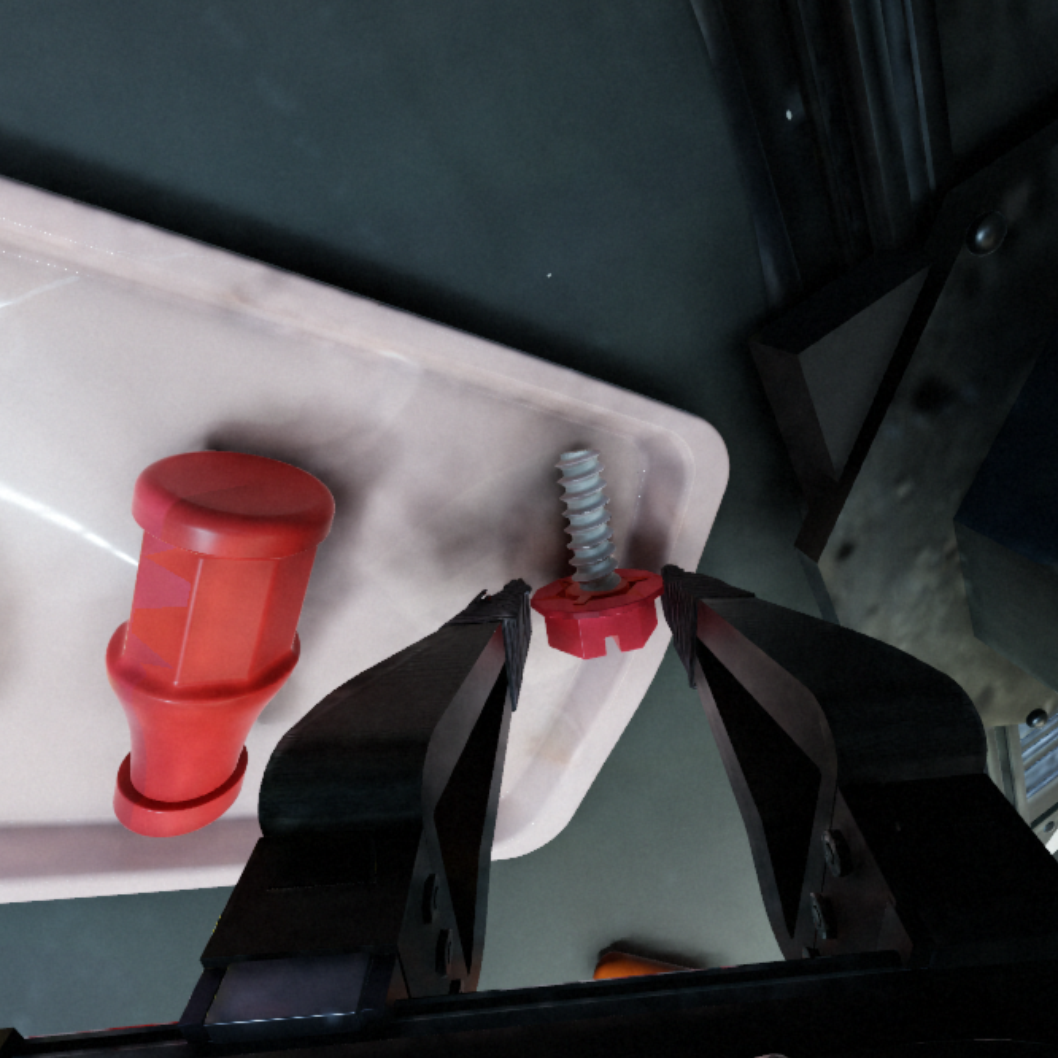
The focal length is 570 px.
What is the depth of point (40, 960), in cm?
15.0
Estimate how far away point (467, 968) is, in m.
0.088
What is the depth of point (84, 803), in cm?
13.5
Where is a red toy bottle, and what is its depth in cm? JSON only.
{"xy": [194, 661], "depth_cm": 9.9}
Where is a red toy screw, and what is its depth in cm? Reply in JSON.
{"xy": [575, 623], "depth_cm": 12.8}
